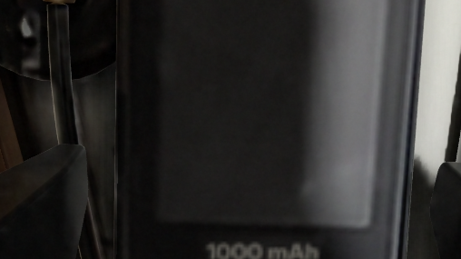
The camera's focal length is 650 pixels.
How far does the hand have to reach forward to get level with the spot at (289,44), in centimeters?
About 1.1 centimeters along the axis.
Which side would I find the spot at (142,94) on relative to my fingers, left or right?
I'm going with left.
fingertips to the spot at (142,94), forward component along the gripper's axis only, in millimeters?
Approximately 7 millimeters.
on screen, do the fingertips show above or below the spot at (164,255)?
In the image, the fingertips are above the spot at (164,255).
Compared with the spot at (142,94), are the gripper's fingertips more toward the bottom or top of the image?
The gripper's fingertips are nearer the bottom of the image than the spot at (142,94).
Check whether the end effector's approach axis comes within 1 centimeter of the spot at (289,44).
no
